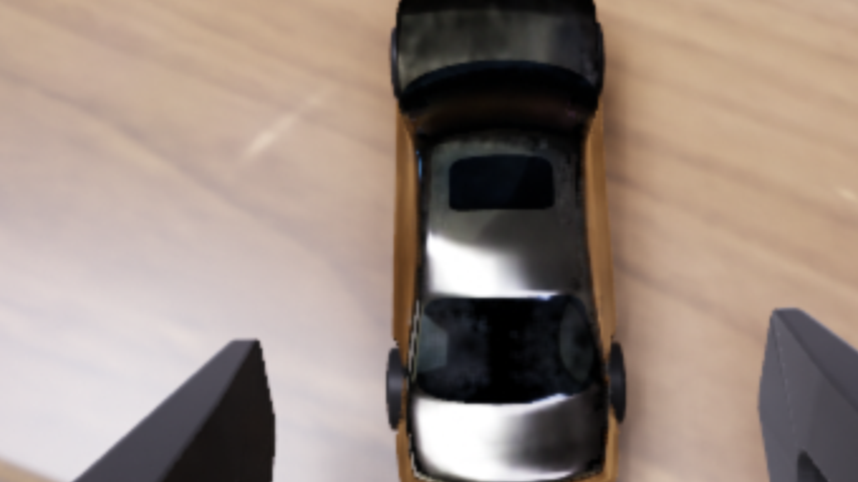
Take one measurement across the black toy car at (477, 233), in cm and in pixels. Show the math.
Real size: about 2.8 cm
Opposite edges: (393, 233), (610, 233)
Size in the image = 610 - 393 = 217 px
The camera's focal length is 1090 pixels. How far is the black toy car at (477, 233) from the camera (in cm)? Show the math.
Depth = focal length * real size / size in the image = 1090 * 2.8 / 217 = 14.1 cm
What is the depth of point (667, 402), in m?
0.14
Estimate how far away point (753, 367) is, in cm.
14.6
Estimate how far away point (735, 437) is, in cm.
14.3
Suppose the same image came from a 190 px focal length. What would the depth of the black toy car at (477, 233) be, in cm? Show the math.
Depth = focal length * real size / size in the image = 190 * 2.8 / 217 = 2.5 cm
